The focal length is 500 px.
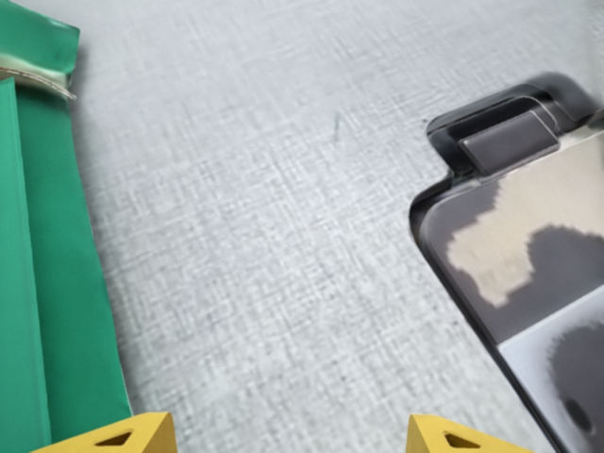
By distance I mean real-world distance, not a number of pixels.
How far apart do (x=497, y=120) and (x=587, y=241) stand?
0.068m

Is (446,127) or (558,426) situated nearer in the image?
(558,426)

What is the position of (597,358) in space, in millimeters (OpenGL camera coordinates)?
(105, -47, -179)

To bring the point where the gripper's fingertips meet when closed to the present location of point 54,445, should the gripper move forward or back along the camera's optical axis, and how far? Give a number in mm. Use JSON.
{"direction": "back", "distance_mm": 17}

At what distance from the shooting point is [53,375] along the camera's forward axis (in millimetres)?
150

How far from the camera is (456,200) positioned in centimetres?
20.8

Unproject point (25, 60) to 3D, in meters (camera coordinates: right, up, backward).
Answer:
(-0.116, 0.070, -0.212)

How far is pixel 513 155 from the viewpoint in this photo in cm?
22.0

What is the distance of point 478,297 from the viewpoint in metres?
0.189

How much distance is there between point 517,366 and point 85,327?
0.484 feet

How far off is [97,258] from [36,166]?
1.61 inches

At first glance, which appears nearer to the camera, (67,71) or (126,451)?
(126,451)

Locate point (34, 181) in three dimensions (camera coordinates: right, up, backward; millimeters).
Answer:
(-97, 16, -182)

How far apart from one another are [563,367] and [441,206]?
7.4cm

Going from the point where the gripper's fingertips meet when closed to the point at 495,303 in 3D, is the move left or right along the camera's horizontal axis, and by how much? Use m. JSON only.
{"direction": "right", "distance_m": 0.074}

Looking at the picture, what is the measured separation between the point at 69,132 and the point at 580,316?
21.2cm

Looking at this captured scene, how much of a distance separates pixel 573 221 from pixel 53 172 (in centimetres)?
20.5

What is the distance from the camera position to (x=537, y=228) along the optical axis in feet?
0.666

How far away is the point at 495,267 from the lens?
195 mm

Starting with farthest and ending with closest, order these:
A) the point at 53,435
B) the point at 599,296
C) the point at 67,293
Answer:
1. the point at 599,296
2. the point at 67,293
3. the point at 53,435

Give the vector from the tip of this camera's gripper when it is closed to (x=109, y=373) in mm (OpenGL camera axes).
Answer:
(-59, -9, -66)

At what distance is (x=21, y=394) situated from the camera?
13.0cm

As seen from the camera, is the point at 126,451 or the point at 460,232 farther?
the point at 460,232

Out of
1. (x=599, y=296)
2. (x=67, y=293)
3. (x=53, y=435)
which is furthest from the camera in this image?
(x=599, y=296)

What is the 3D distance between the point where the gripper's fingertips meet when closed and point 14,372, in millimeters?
83

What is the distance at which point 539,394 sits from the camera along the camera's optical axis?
0.173 meters

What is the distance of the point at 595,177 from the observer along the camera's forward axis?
0.215m
